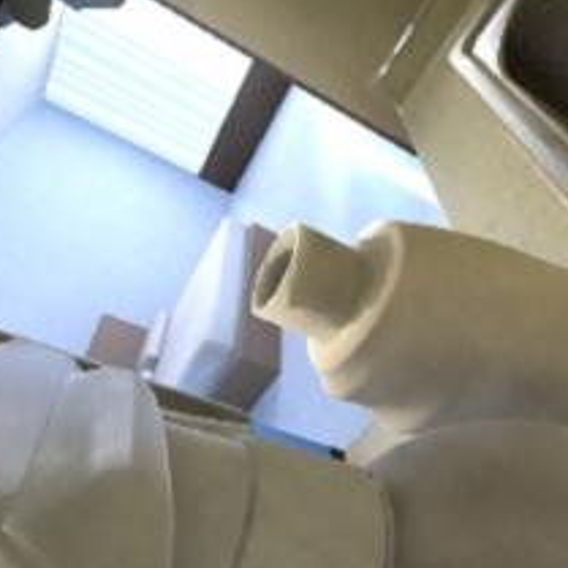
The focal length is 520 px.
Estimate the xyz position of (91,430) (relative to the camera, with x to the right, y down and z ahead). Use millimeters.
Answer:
(-21, 17, 58)

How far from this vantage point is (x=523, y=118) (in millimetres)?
424

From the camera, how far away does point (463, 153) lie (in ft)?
1.63

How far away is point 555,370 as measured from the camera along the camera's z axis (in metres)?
0.12

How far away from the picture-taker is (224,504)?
0.215ft

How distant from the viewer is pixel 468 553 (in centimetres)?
7.0

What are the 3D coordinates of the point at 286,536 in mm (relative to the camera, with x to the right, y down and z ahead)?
(1, 34, 66)

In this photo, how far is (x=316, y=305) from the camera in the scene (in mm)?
116

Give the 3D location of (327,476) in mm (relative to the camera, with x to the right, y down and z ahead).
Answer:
(7, 29, 74)

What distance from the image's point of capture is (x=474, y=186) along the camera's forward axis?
0.46m

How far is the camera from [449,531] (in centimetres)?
7.2

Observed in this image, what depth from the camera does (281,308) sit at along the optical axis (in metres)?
0.12
